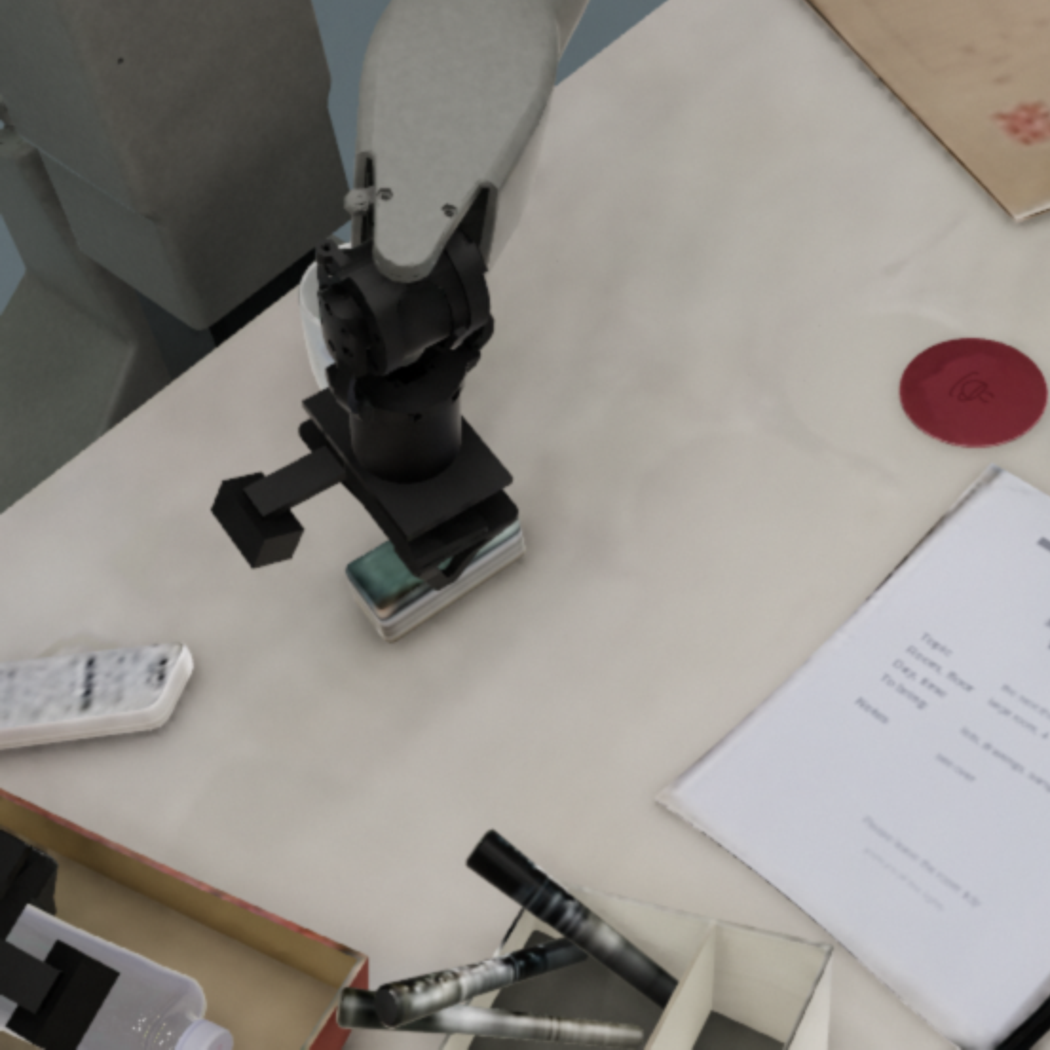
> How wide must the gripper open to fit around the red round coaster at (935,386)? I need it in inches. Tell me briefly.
My estimate is 3.6 inches.
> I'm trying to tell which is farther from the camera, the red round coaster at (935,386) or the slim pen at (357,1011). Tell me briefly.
The red round coaster, by depth.
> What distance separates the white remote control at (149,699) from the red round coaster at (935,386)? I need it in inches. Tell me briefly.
approx 20.0 inches
